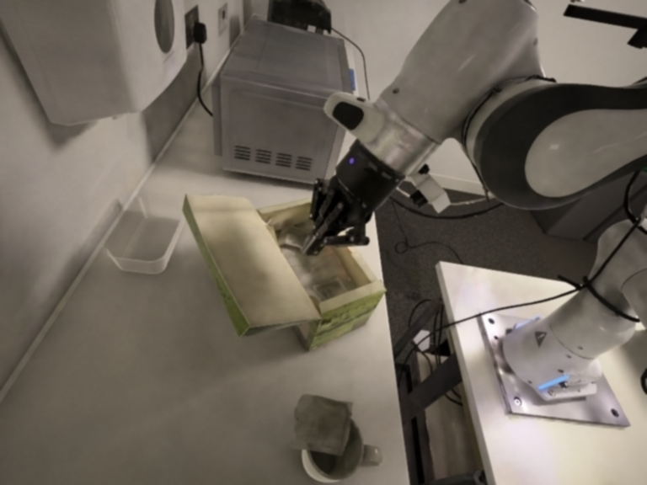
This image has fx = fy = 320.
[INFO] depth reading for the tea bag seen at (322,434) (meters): 0.385
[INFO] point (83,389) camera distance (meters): 0.460
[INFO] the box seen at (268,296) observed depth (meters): 0.458
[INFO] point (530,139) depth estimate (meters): 0.240
